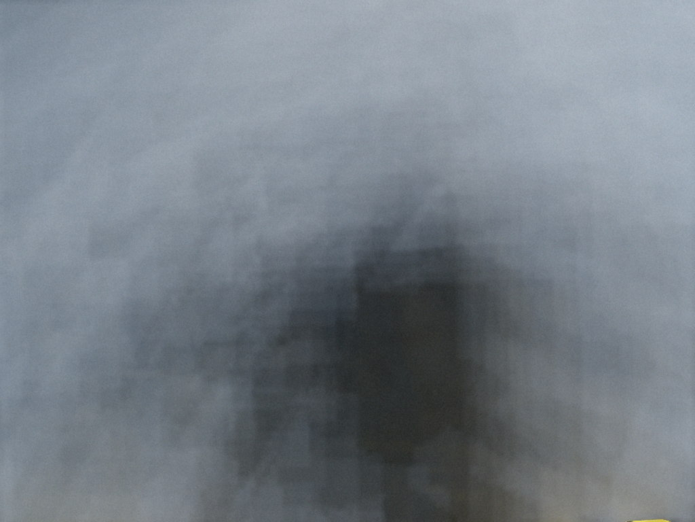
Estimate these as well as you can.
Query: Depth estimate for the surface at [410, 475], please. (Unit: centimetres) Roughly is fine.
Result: 8 centimeters
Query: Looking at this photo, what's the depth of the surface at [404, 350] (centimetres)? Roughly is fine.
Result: 8 centimeters
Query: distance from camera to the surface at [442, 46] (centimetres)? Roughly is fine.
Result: 8 centimeters
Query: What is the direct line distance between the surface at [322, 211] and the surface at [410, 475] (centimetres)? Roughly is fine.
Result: 3 centimeters
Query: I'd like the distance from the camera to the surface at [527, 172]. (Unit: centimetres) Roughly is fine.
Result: 8 centimeters
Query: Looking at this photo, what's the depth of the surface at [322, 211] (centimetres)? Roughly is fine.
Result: 8 centimeters
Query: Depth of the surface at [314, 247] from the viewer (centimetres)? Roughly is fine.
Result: 8 centimeters
